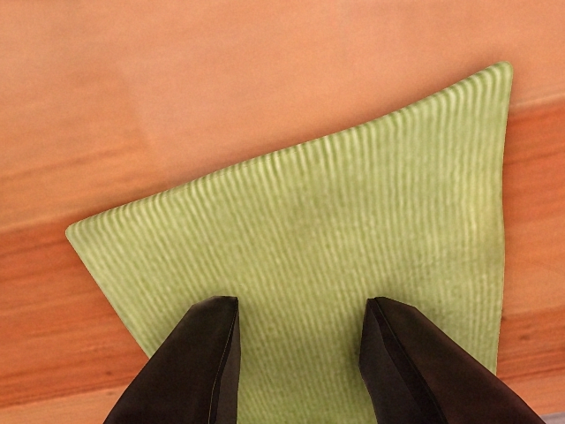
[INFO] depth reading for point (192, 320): 2.4 inches.
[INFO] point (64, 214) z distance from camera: 2.7 inches.
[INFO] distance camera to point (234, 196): 2.4 inches.
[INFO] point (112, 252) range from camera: 2.6 inches.
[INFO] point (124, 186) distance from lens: 2.6 inches.
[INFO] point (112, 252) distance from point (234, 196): 1.4 inches.
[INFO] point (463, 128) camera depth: 2.2 inches.
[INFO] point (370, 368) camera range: 2.7 inches.
